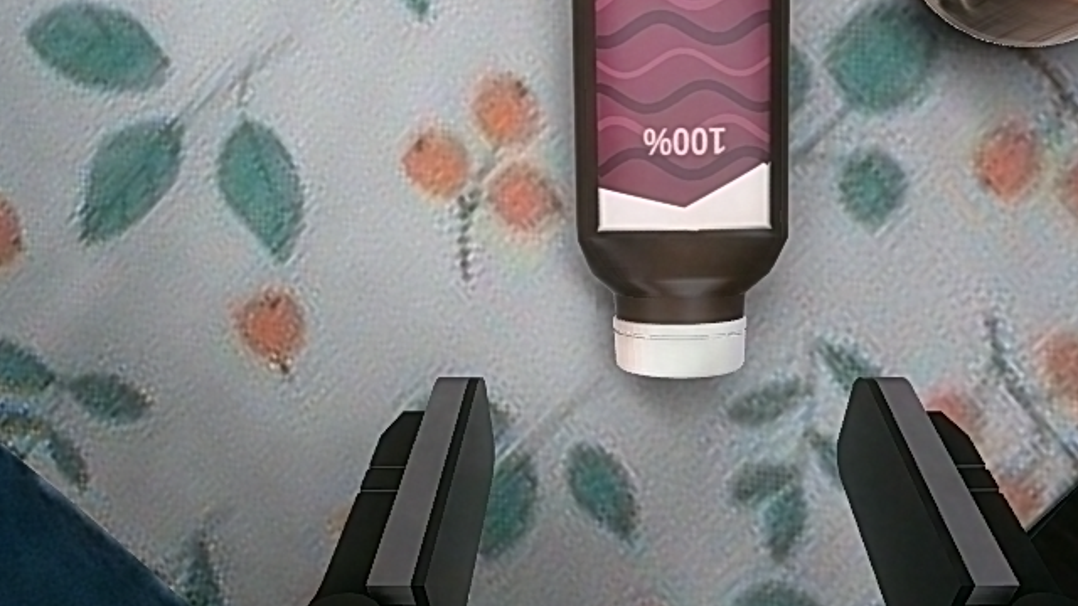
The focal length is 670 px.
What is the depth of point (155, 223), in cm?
21.3
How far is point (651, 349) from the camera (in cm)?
17.4
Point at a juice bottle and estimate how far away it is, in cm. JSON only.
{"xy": [721, 100], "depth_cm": 16.3}
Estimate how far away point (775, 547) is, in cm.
21.7
